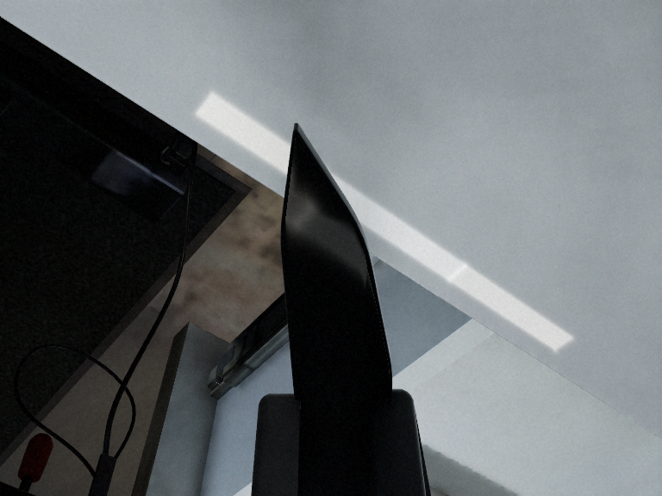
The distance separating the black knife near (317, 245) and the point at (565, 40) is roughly 0.073 metres.
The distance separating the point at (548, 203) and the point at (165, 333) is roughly 1.346 metres.
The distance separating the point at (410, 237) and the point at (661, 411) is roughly 0.097 metres.
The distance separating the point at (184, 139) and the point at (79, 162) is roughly 0.157 metres.
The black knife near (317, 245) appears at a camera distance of 0.086 metres.
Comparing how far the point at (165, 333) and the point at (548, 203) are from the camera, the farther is the point at (165, 333).
